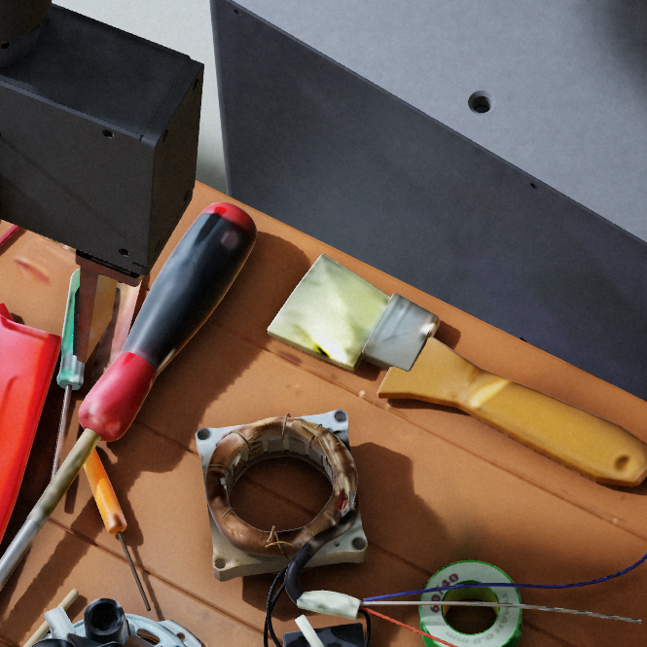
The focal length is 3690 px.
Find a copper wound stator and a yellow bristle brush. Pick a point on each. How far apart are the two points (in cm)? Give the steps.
Copper wound stator: pixel (236, 559), depth ≈ 155.7 cm
Yellow bristle brush: pixel (370, 316), depth ≈ 161.7 cm
Difference in the image plane ≈ 11.8 cm
Depth difference = 161.7 - 155.7 = 6.0 cm
Total distance = √(difference in the image plane² + depth difference²) = √(11.8² + 6.0²) = 13.2 cm
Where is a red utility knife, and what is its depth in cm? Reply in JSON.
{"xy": [3, 465], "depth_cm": 159.3}
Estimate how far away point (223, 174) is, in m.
2.062
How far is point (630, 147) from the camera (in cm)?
168.1
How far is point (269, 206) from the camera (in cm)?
189.5
